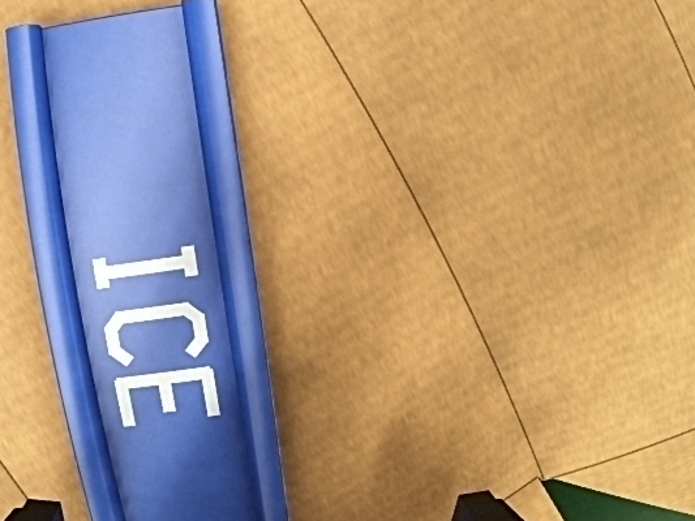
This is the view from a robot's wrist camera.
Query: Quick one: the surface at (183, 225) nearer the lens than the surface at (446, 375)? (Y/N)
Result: Y
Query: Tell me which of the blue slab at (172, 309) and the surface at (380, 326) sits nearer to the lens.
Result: blue slab at (172, 309)
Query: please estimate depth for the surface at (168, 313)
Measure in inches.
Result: 6.5
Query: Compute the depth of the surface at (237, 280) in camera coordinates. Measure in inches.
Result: 6.4
